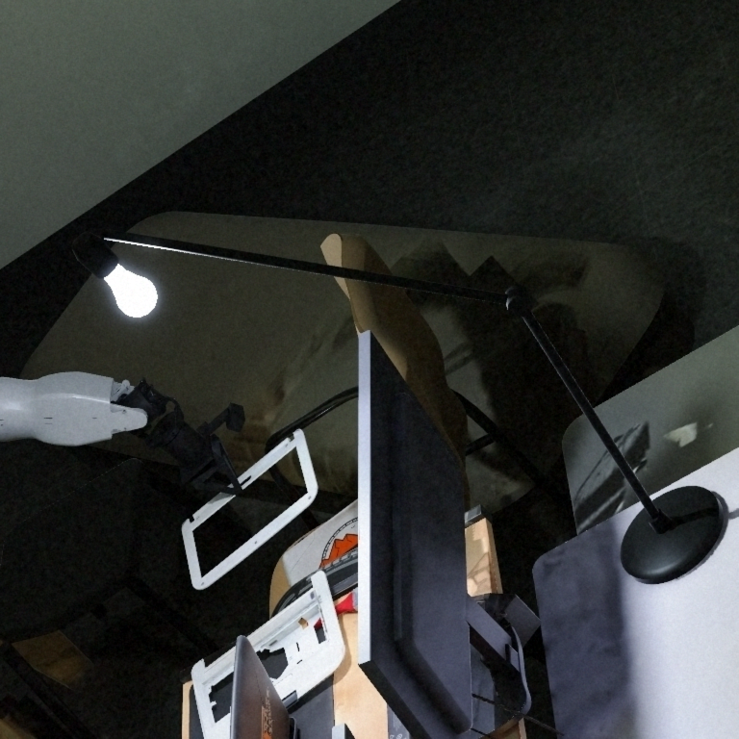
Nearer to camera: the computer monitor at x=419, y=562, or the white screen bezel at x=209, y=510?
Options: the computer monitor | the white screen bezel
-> the computer monitor
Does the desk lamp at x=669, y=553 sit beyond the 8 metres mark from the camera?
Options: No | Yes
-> No
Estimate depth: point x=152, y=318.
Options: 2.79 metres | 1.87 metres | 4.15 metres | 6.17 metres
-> 6.17 metres
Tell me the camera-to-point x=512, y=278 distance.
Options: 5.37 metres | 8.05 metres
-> 5.37 metres
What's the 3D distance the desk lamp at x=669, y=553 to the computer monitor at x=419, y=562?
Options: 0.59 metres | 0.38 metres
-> 0.38 metres
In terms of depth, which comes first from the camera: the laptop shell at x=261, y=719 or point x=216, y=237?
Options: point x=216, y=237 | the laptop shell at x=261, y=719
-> the laptop shell at x=261, y=719
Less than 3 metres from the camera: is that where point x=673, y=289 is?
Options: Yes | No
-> No
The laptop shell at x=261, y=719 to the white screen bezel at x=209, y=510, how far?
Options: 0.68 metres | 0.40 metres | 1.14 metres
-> 0.68 metres
